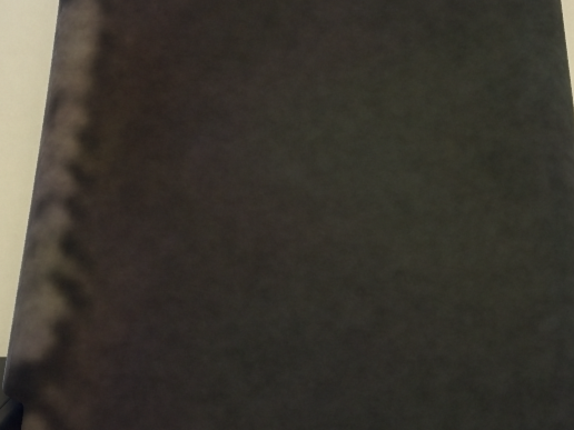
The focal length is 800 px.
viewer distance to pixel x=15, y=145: 0.112m.
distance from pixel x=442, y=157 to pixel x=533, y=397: 0.021m.
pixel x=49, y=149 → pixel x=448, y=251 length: 0.035m.
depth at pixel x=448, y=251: 0.065m.
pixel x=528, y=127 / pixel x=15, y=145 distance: 0.073m.
